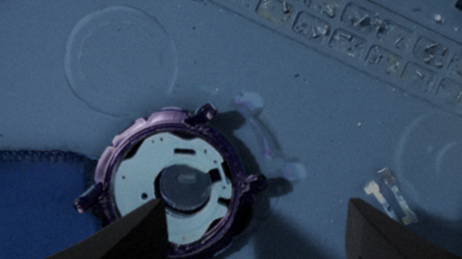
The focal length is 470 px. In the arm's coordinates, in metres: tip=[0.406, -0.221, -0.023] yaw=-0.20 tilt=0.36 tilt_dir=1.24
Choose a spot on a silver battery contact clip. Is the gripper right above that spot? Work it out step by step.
Silver battery contact clip: pixel (371, 188)
Spot straight below the gripper: (252, 185)
Error right in the image ≈ 0.045 m
Error up in the image ≈ -0.006 m
Image right, in the arm's axes = (cos(yaw), sin(yaw)) = (cos(-0.20), sin(-0.20)) = (0.980, -0.199)
Image up, in the arm's axes = (-sin(yaw), cos(yaw)) = (0.199, 0.980)
Move = error right × image right + error up × image up = 0.045 × (0.980, -0.199) + (-0.006) × (0.199, 0.980) = (0.043, -0.015) m
Target = tip + move = (0.406, -0.221) + (0.043, -0.015) = (0.449, -0.236) m
Length of the move = √(0.043² + (-0.015)²) = 0.046 m
Lined up (within 0.02 m)? 0.046 ≥ 0.02, so no
